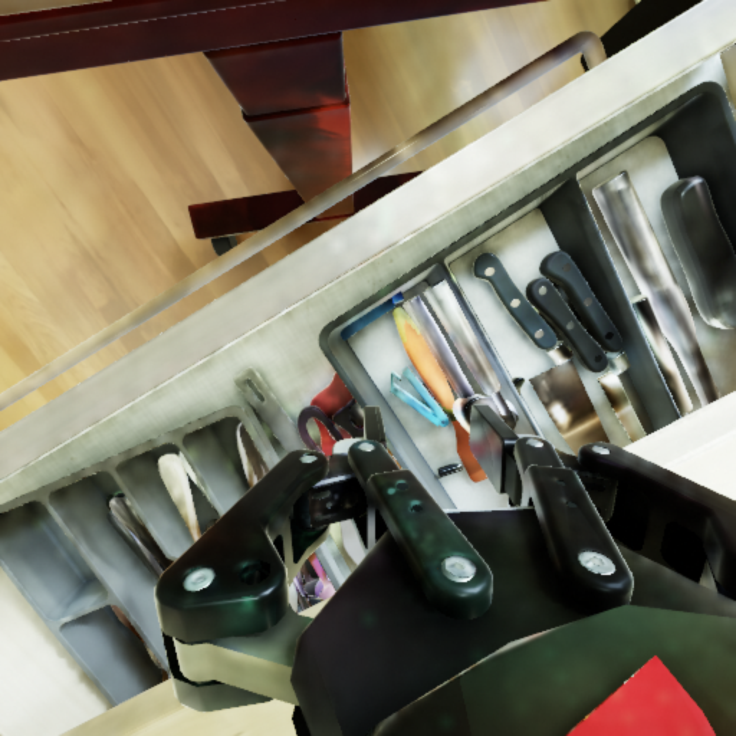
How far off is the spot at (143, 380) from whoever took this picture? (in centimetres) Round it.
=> It's about 19 centimetres away.
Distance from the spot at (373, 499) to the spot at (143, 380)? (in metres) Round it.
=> approx 0.14 metres
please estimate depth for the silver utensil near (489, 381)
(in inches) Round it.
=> 12 inches.
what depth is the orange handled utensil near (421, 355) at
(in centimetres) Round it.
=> About 32 centimetres.
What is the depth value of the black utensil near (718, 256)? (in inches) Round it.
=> The camera is 12 inches from the black utensil near (718, 256).
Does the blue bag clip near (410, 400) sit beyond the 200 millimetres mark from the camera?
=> Yes.
